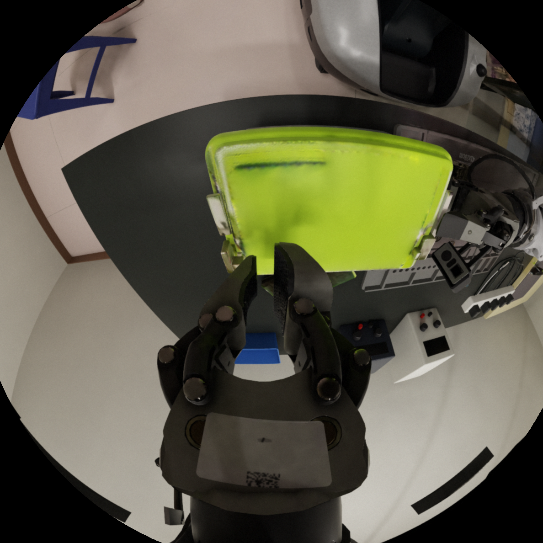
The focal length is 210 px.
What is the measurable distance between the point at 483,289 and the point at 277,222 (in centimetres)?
71.2

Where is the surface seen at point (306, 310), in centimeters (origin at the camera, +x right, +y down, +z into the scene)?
(1.3, 1.5, 7.7)

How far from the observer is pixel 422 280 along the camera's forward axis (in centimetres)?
34.5

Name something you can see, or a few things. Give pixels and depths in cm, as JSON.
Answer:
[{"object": "blue stool", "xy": [110, 100], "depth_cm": 49.2}, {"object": "bench power supply", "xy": [413, 355], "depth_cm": 40.5}]

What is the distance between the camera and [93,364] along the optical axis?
25.63 inches

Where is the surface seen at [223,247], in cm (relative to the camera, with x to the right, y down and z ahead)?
(-3.5, -1.7, 14.9)

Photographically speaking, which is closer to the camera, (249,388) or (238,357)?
(249,388)

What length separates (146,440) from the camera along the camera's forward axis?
46.6cm

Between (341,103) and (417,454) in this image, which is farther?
(417,454)

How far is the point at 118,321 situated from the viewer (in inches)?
32.07

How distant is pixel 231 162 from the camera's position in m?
0.105

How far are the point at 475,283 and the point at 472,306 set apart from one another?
0.312ft

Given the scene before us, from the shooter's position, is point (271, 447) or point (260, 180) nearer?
point (271, 447)

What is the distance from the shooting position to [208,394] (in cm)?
5.6

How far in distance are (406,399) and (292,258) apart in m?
0.757

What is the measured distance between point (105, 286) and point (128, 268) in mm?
990

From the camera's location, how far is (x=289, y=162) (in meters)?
0.105

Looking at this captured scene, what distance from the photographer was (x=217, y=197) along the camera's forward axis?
0.399 ft
